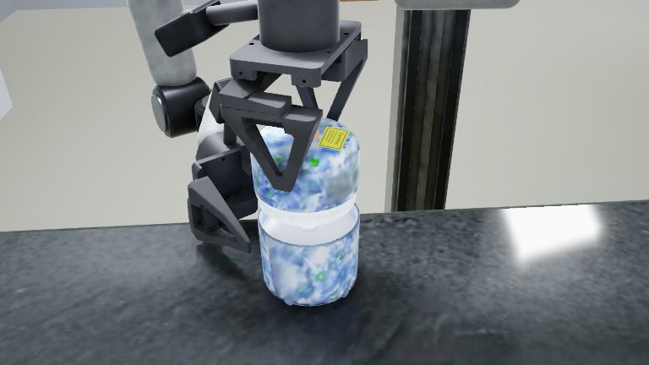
I need to know which is nearer the camera, the surface at (223, 147) or the blue patterned cup seen at (311, 269). Return JSON.
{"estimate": "blue patterned cup seen at (311, 269)"}

I need to know which is nearer the camera, the surface at (437, 166) or the surface at (327, 182). Return JSON.
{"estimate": "surface at (327, 182)"}

I need to know which is nearer the camera, the surface at (426, 49) or the surface at (225, 196). Return JSON.
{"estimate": "surface at (225, 196)"}

I need to know which is nearer the camera, the surface at (319, 172) or the surface at (429, 179). Return JSON.
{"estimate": "surface at (319, 172)"}

